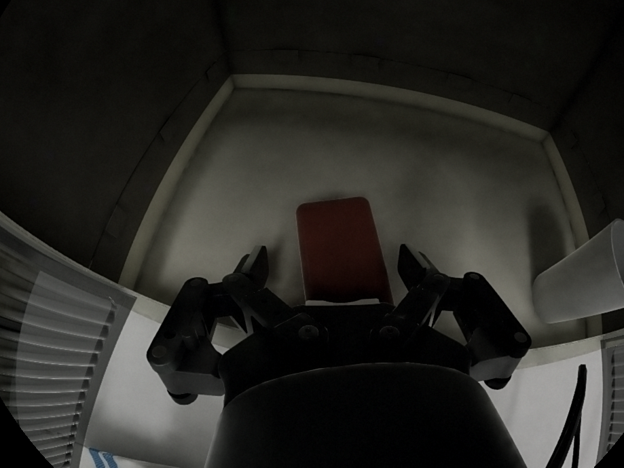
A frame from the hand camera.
Q: What forward distance along the approach axis separates the fingertips from the spot at pixel (489, 188)? Answer in centimeters. Number only.
A: 7
Q: how far is the spot at pixel (517, 189) in front of gripper along the direction its pointing
Answer in centimeters. Number only.
A: 7
Q: Advance the TCP 6 centimetres along its approach direction: would it remain short of the spot at pixel (461, 244)?
A: no
Q: What left-right and up-down translation of the end effector aligns it with the spot at pixel (517, 189), leaving depth alone? Answer in centimeters.
A: 21 right, 3 up
Q: In the wrist-mounted camera's frame, is an up or a down shift needed to point at the spot at pixel (489, 188)?
A: up
Q: Q: in the gripper's frame, how should the end effector translate to align with the spot at pixel (461, 244)? Answer in centimeters.
A: 11 right, 1 down
Q: Where's the spot at pixel (489, 188) relative to the claw, left or right?
A: right
